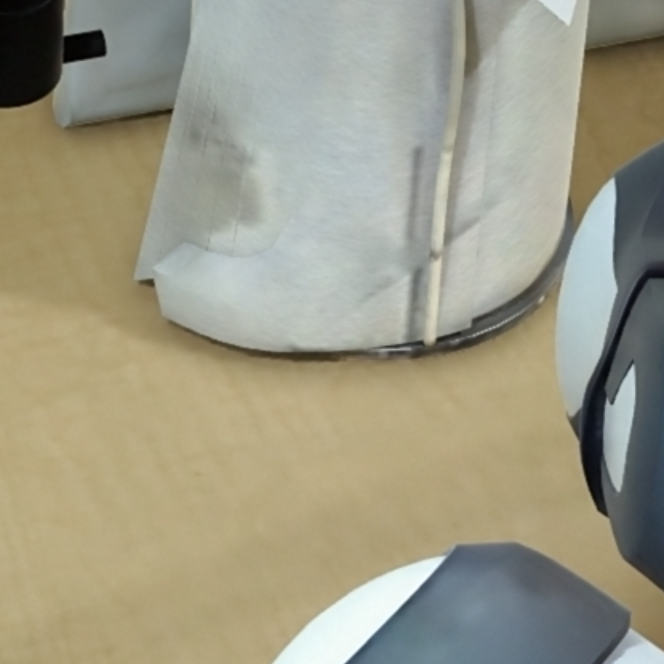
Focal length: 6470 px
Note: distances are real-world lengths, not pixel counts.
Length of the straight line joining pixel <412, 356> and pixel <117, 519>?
0.13 m
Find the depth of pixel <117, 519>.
2.25 m
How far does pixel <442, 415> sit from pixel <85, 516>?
0.14 m
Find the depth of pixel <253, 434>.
2.29 m
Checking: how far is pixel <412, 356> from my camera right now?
2.32 m
